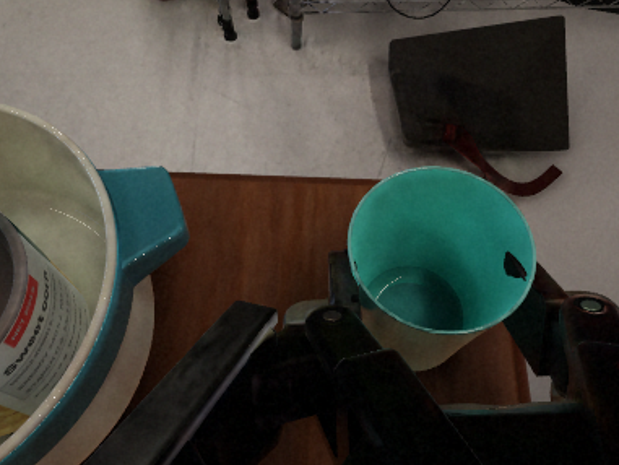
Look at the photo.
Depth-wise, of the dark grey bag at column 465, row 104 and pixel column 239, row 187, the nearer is pixel column 239, row 187.
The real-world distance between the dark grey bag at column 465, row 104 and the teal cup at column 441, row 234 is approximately 0.884 m.
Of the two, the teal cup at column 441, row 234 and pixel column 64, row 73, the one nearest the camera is the teal cup at column 441, row 234.
